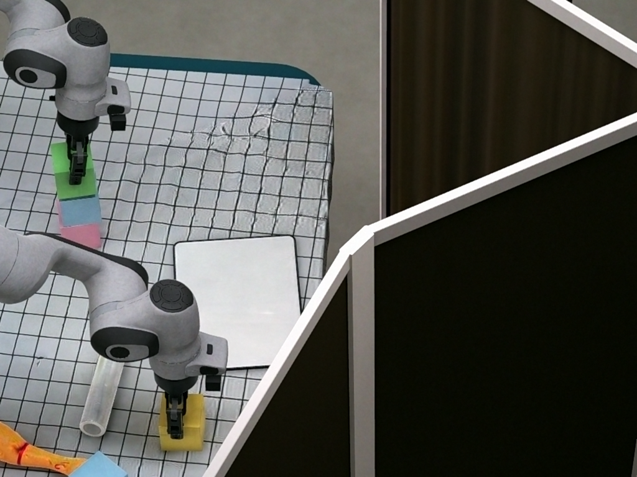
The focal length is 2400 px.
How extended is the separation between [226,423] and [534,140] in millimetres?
867

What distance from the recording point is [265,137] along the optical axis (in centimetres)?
461.1

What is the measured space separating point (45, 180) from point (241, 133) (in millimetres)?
385

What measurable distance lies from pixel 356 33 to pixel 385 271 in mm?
2687

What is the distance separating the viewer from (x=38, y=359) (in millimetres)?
4274

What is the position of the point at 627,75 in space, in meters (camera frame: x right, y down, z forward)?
(0.433, -0.229, 3.371)

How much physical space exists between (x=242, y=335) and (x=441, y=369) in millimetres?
919

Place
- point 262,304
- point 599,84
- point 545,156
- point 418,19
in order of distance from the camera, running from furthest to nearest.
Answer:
point 262,304 > point 418,19 > point 599,84 > point 545,156

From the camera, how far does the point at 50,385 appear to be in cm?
423.7

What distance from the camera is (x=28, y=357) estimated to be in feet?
14.032

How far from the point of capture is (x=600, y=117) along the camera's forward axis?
347.5 centimetres

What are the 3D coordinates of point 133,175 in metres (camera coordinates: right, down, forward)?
(-0.351, -0.120, 4.554)

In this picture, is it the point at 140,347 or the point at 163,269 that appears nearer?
the point at 140,347

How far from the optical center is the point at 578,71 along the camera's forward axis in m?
3.448

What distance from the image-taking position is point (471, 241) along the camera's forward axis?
127.60 inches

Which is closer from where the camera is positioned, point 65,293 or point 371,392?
point 371,392

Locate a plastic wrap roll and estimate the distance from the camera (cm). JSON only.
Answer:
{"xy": [93, 414], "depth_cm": 413.7}

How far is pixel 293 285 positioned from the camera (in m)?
4.367
